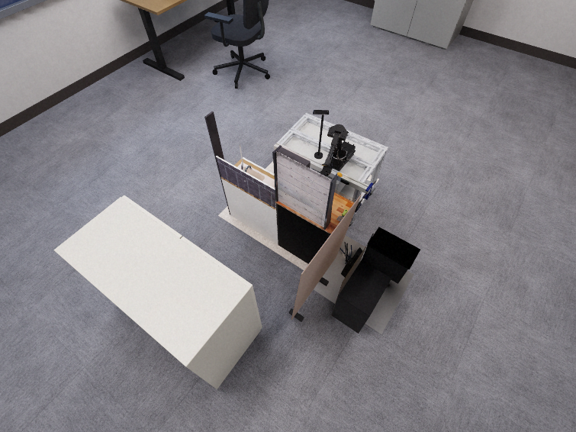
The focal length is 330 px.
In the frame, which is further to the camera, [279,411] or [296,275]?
[296,275]

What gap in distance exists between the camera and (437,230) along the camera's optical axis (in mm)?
2487

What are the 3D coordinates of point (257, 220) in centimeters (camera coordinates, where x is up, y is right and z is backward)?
(-3.5, -21.9, -233.6)

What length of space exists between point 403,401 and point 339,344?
451mm

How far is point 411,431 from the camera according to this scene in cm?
176.4

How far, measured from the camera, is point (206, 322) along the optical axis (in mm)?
1380

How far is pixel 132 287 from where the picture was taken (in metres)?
1.469

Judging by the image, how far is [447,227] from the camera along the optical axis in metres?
2.506

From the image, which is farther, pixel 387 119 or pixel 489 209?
pixel 387 119

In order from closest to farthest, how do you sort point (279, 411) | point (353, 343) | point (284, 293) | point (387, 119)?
1. point (279, 411)
2. point (353, 343)
3. point (284, 293)
4. point (387, 119)

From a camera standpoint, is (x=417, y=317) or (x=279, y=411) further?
(x=417, y=317)

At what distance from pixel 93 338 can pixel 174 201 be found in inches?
43.63

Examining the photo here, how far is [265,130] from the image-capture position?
10.262 feet

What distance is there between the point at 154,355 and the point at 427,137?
284.9cm

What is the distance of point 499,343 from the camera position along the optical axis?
202.2cm

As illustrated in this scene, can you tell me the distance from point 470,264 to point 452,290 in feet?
0.863

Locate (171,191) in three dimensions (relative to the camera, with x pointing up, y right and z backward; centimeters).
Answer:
(20.5, -96.6, -270.5)

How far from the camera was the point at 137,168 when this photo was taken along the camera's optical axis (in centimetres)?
285.0

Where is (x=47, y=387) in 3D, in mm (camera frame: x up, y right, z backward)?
(-990, -1390, -1882)

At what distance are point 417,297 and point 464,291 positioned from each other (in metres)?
0.323

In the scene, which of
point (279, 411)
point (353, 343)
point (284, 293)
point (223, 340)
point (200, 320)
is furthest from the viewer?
point (284, 293)

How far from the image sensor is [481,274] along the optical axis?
228.5cm

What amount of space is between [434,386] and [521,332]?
0.692 m
